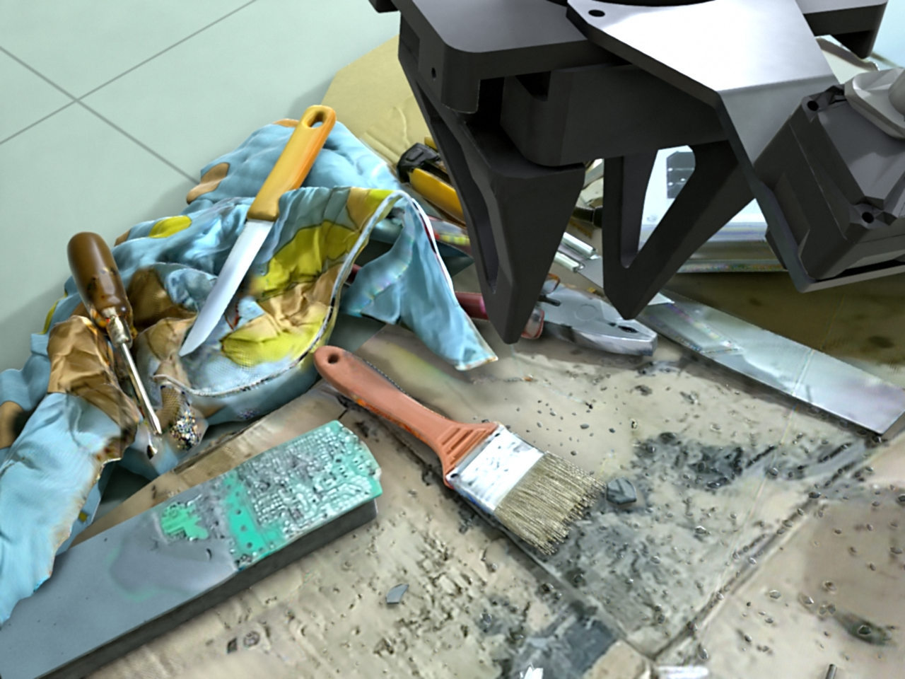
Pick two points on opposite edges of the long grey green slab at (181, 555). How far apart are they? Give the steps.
True size ≈ 5.2 cm
Edge pixels: (155, 505), (209, 608)
Apparent size = √((209 - 155)² + (608 - 505)²) = 116 px
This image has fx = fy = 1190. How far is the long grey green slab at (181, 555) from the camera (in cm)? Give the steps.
Depth = focal length × true size / apparent size = 1190 × 5.2 / 116 = 53.3 cm
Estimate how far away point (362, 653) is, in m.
0.49
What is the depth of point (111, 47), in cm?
82.0
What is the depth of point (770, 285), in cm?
60.9
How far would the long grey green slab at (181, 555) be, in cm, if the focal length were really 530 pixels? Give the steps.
Depth = focal length × true size / apparent size = 530 × 5.2 / 116 = 23.8 cm
